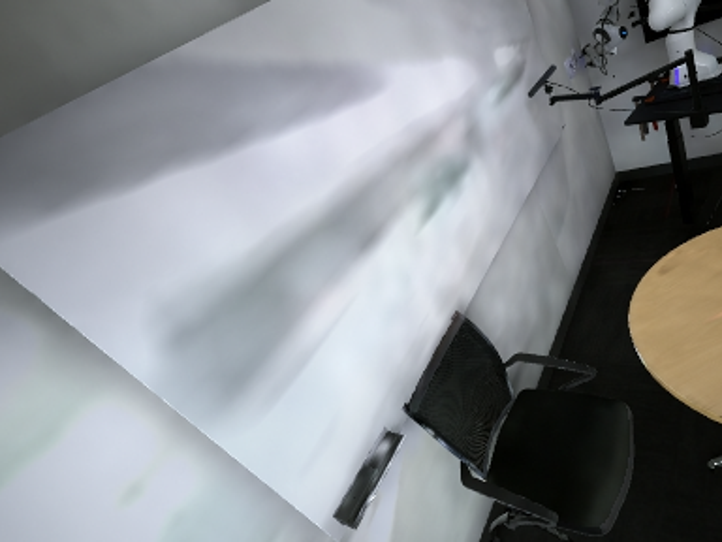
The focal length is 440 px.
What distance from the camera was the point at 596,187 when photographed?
2927 mm

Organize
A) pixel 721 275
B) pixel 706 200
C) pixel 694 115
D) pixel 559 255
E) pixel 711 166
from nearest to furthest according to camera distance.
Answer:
pixel 721 275
pixel 694 115
pixel 559 255
pixel 706 200
pixel 711 166

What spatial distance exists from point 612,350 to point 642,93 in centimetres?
181.2

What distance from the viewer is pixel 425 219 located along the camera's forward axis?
5.245ft

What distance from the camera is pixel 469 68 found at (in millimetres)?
1834

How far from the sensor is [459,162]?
1760mm

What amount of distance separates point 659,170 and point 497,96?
189.7 cm

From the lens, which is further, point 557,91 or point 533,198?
point 557,91

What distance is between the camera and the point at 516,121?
2105 millimetres

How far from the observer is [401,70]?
5.046ft

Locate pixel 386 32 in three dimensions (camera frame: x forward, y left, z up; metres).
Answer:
(1.493, -0.097, 0.803)

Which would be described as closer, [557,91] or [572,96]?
[572,96]

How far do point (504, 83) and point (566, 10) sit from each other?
1.163m

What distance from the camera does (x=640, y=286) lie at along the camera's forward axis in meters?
1.497

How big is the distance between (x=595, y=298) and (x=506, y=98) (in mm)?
1311

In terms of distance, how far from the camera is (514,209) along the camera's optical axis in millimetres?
2058

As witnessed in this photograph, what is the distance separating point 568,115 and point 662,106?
640 millimetres

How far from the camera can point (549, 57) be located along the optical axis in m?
2.462

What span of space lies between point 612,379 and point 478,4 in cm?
187.1

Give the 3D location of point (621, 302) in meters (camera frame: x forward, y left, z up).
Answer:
(2.401, -1.512, -0.178)

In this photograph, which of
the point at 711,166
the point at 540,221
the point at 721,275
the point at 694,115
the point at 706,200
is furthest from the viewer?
the point at 711,166

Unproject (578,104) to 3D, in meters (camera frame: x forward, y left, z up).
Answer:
(2.741, -1.427, 1.085)
